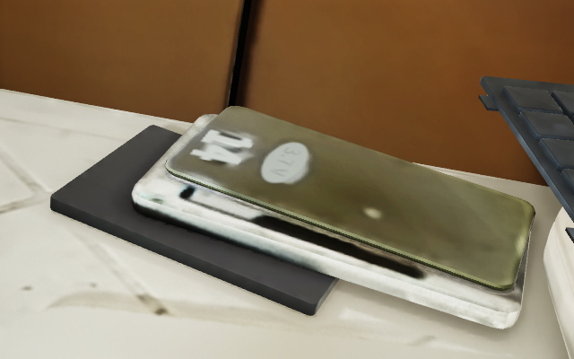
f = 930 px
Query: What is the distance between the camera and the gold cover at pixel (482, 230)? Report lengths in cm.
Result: 30.0 centimeters, roughly.
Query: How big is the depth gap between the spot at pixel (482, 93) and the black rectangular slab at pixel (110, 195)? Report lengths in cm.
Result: Around 14.8 centimeters, I think.
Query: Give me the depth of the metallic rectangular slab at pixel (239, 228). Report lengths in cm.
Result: Approximately 28.4 centimeters.
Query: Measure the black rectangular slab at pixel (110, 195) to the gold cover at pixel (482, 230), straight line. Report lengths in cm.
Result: Close to 12.1 centimeters.
